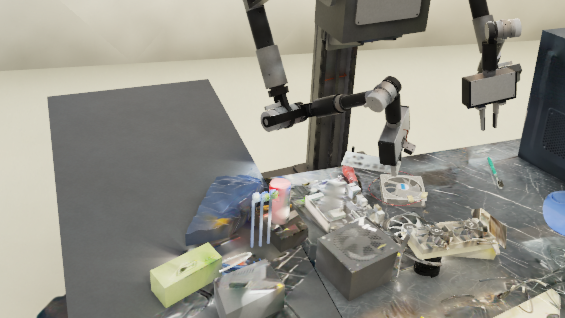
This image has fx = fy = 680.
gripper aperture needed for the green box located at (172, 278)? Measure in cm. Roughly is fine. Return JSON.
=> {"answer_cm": 9}
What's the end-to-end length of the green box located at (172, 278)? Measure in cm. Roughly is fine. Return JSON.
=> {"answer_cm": 18}
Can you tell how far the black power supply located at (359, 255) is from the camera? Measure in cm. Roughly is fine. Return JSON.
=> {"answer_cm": 158}
